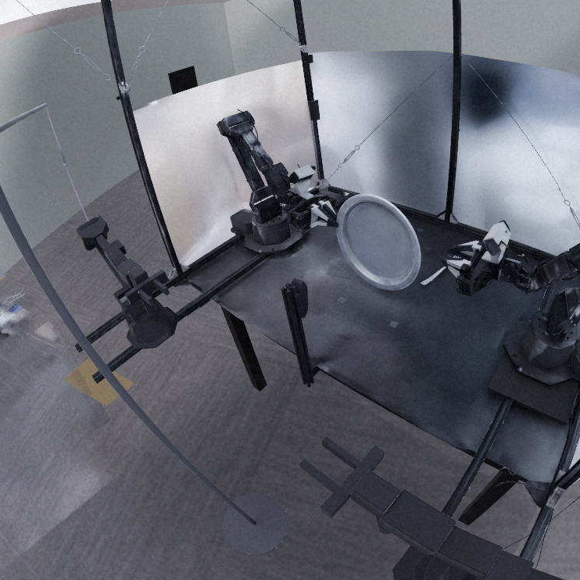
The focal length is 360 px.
the plate at 364,245 camera depth (mm): 933
less depth (pixel 343,294 vs pixel 529,484): pixel 529,484
pixel 311,245 farther than pixel 372,392 by (mm): 472
distance pixel 372,392 to pixel 311,245 (mm): 616
